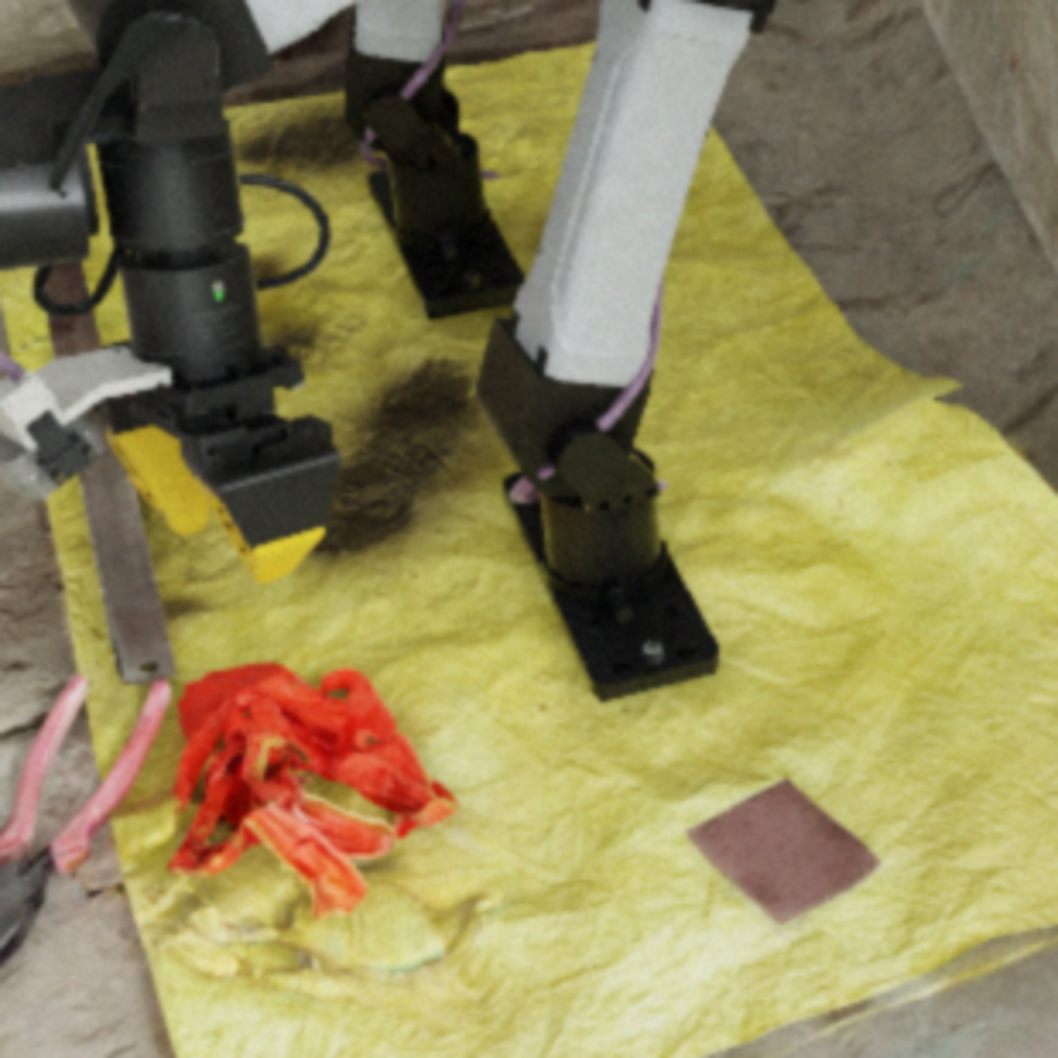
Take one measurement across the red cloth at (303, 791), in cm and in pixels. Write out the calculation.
Physical span ≈ 14.6 cm
Opposite edges: (175, 782), (457, 803)
Apparent span = √((457 − 175)² + (803 − 782)²) = 283 px
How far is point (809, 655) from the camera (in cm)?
106.2
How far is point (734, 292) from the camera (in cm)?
136.6
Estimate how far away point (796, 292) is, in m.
1.362
